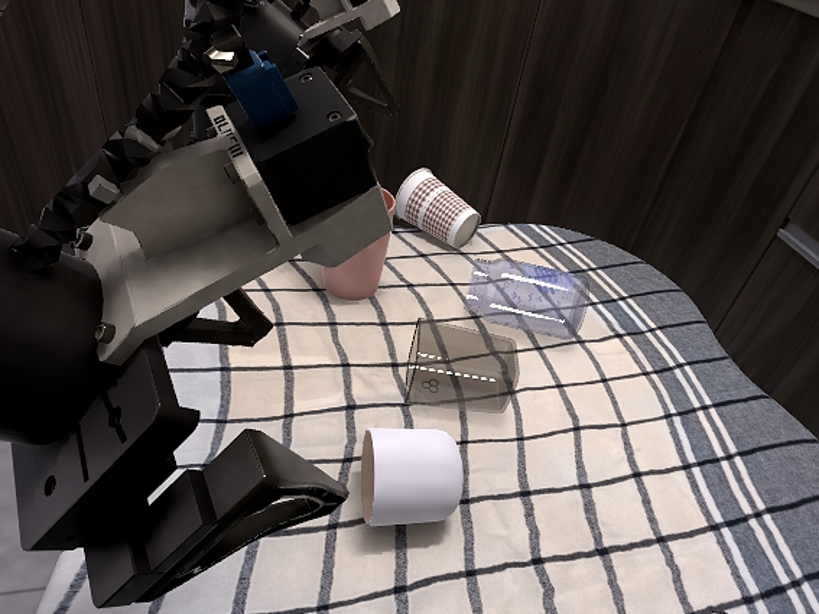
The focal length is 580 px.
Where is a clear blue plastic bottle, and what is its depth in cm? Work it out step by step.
Position in the image: (523, 305)
Edge pixels: (469, 284), (586, 310)
Apparent span = √((586 − 469)² + (310 − 284)²) = 120 px
Actual span ≈ 12.1 cm
Distance from the camera = focal length × actual span / apparent span = 580 × 12.1 / 120 = 58.5 cm
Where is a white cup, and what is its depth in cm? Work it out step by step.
Position in the image: (390, 465)
Edge pixels: (412, 429), (412, 522)
Apparent span = 522 − 429 = 93 px
Actual span ≈ 6.4 cm
Distance from the camera = focal length × actual span / apparent span = 580 × 6.4 / 93 = 39.9 cm
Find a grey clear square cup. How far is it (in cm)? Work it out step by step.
Position in the image: (435, 360)
Edge pixels: (457, 408), (469, 329)
Apparent span = √((469 − 457)² + (408 − 329)²) = 80 px
Actual span ≈ 7.1 cm
Distance from the camera = focal length × actual span / apparent span = 580 × 7.1 / 80 = 51.5 cm
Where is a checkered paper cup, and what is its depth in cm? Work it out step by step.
Position in the image: (429, 192)
Edge pixels: (401, 183), (469, 242)
Apparent span = √((469 − 401)² + (242 − 183)²) = 90 px
Actual span ≈ 11.3 cm
Distance from the camera = focal length × actual span / apparent span = 580 × 11.3 / 90 = 72.8 cm
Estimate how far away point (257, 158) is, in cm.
14.7
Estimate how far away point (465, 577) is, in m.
0.41
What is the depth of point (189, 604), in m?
0.35
